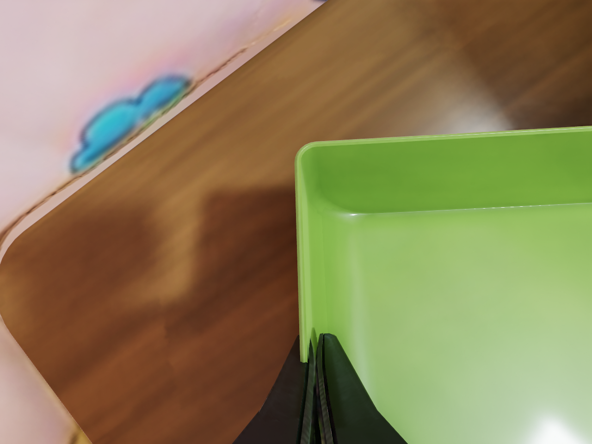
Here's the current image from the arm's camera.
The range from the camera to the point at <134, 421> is 7.9 inches.
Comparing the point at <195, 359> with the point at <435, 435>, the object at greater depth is the point at <195, 359>.
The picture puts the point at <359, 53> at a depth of 7.3 inches.
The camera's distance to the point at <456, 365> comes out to 4.5 inches.
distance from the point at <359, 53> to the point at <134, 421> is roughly 8.8 inches
